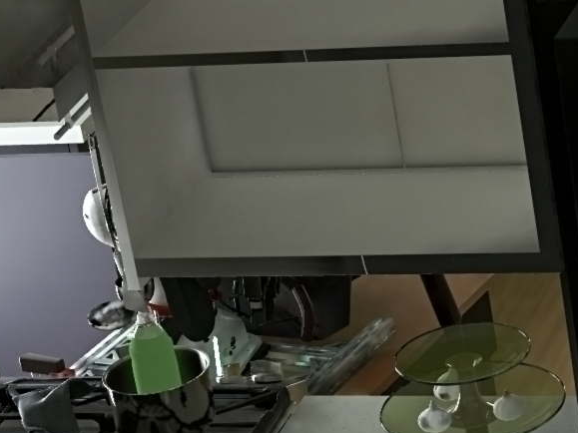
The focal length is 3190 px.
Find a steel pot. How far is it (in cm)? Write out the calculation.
Position in the image: (167, 413)
Endpoints: (111, 408), (212, 388)
Size in the image = √((212 - 111)² + (408 - 388)²) = 103 px
True size ≈ 16.0 cm
Distance = focal length × true size / size in the image = 3190 × 16.0 / 103 = 495.5 cm
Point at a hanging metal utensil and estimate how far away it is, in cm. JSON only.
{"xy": [105, 318], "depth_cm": 461.8}
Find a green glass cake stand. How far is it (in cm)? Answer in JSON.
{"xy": [460, 365], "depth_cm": 474.1}
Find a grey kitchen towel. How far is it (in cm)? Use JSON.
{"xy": [55, 424], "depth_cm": 510.7}
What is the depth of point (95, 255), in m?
6.558
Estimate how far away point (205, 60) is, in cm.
422.6
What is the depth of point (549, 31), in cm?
414.7
